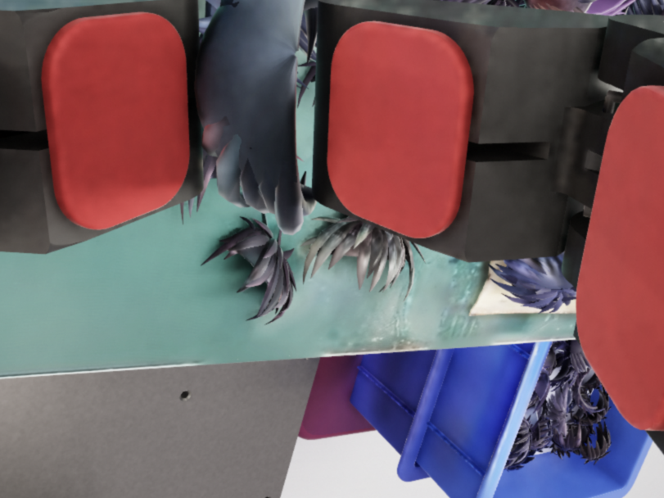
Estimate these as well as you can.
Q1. depth of point 631,221
A1. 8.1 centimetres

Q2. For my depth test, please say which of point 51,174 and point 551,277 is the farther object.
A2. point 551,277

Q3. Measure the straight-line distance from point 51,174 to point 631,221.
A3. 8.4 centimetres

Q4. What is the true 3D distance from point 98,479 to point 551,277?
A4. 50.3 centimetres

Q5. How far apart are point 609,209 and point 385,426 in real space, point to point?
A5. 83.8 centimetres

